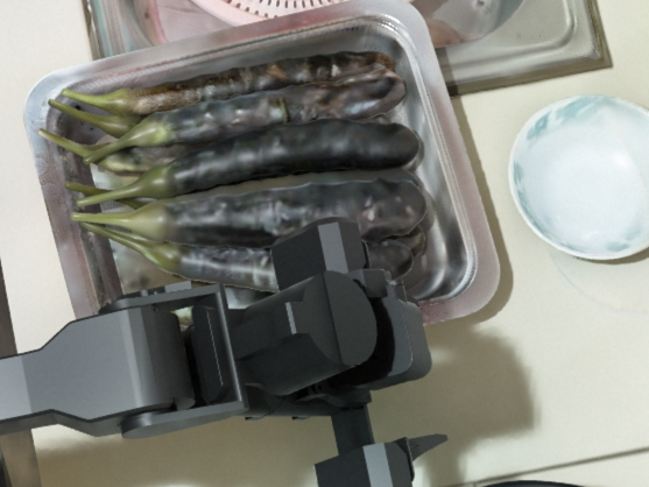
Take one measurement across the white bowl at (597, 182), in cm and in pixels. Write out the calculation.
True size ≈ 12.5 cm
Edges: (578, 94), (578, 256)
Size in the image = 256 - 94 = 162 px
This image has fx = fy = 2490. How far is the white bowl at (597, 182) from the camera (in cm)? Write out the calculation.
Depth = focal length · true size / size in the image = 2490 · 12.5 / 162 = 192.1 cm
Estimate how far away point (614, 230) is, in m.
1.910
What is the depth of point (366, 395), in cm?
150.9
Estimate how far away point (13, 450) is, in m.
2.638
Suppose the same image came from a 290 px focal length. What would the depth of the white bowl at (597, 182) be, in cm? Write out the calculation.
Depth = focal length · true size / size in the image = 290 · 12.5 / 162 = 22.4 cm
